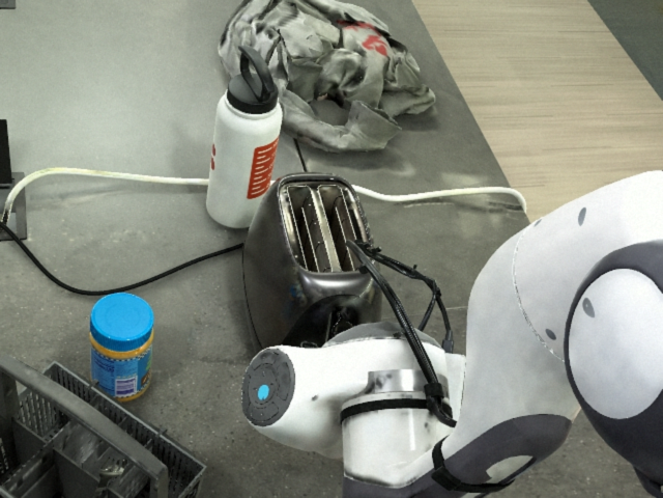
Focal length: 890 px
### Which one is closer up, the black cable at (55, 280) or the spot at (334, 402)?
spot at (334, 402)

### So how far away from us is the white water bottle at (235, 192) in this picture (cm)? Roughly is fine. Leave out the unit.
128

### Estimate how far the white water bottle at (235, 192) lies from the spot at (421, 126) in the physical scene. Report lengths in cm. Roughly is fine. Leave out the unit.
46

### Does the camera see the spot at (35, 421) at a greater distance than the spot at (325, 432)?
Yes.

### quick q: the spot at (421, 126) under 80cm from the cam?
No.

### The spot at (314, 183) is less than 60cm from camera, true?
No.

### What's the camera's distance to the spot at (114, 214) (cm)? Roughly is fine. Leave out the unit.
132

### What depth does the camera see the spot at (593, 472) at (cm)? Roughly is fine. Leave out the unit.
117

